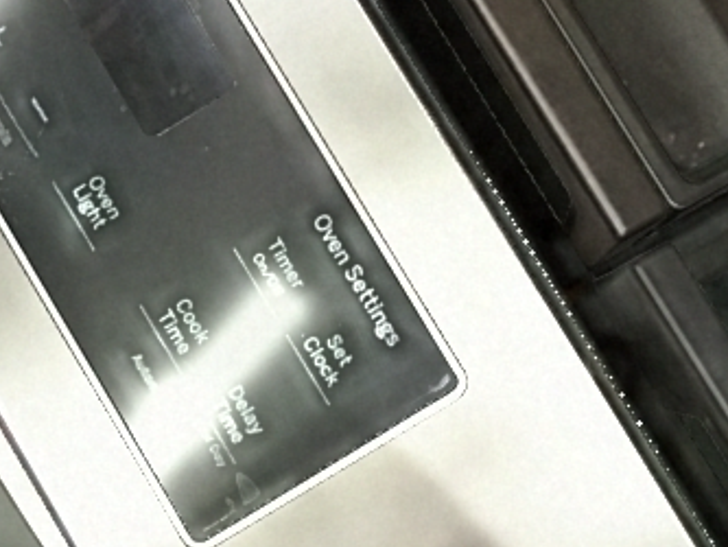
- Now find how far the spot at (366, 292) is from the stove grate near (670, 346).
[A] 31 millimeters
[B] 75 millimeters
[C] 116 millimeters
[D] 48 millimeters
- B
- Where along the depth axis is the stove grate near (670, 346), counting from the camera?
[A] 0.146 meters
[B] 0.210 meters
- B
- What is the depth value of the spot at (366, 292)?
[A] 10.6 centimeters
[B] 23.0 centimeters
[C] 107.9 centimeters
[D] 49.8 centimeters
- B
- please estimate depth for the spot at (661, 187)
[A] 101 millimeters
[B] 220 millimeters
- B
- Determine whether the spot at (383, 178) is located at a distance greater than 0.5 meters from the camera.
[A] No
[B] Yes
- A
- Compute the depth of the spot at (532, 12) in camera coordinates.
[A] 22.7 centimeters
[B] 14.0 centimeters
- A
